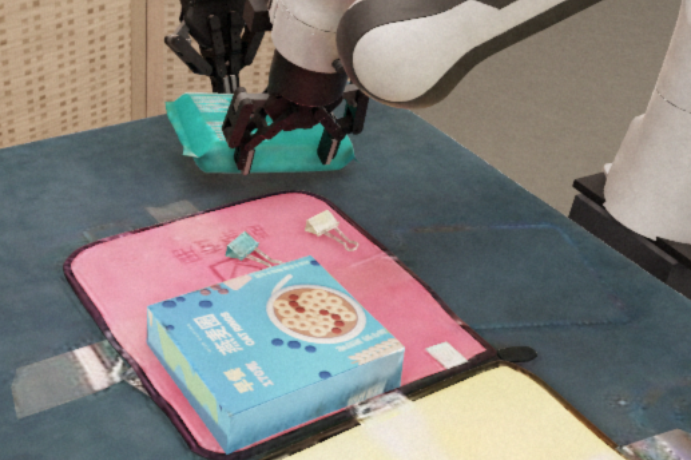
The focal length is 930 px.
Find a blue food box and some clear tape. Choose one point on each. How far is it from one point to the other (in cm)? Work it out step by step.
Blue food box: at (219, 348), depth ≈ 72.6 cm
Clear tape: at (35, 384), depth ≈ 74.2 cm
Difference in the image plane ≈ 15.1 cm
Depth difference = 74.2 - 72.6 = 1.6 cm
Total distance = √(difference in the image plane² + depth difference²) = √(15.1² + 1.6²) = 15.2 cm
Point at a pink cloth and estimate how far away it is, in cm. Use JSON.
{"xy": [170, 268], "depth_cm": 87.4}
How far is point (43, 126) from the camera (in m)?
1.507
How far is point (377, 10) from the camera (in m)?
0.681
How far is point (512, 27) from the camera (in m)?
0.650
